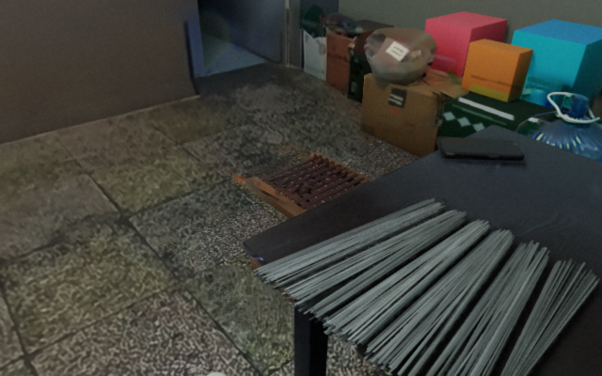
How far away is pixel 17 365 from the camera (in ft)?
3.547

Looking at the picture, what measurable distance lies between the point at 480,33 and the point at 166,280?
5.490ft

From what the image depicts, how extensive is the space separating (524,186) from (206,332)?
815mm

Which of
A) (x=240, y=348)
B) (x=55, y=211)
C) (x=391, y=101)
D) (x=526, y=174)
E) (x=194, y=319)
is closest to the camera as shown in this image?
(x=526, y=174)

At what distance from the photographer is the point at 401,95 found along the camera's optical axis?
1.938 metres

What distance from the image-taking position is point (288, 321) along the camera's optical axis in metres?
1.197

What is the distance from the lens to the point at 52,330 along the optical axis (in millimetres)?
1169

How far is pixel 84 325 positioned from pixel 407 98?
144.1 centimetres

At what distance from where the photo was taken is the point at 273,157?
1.963m

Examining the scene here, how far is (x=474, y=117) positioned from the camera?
1.720 meters

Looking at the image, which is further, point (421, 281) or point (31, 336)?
point (31, 336)

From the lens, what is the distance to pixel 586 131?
1.256 metres

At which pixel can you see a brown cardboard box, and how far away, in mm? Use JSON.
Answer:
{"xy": [415, 112], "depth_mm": 1910}

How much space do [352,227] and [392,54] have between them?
1.367 meters

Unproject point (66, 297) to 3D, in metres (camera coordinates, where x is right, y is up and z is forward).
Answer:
(-0.647, -0.302, 1.266)

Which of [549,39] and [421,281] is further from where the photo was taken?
[549,39]

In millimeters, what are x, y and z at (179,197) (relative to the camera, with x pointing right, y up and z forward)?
(-449, -36, 1693)

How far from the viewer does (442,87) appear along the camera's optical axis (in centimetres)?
192.3
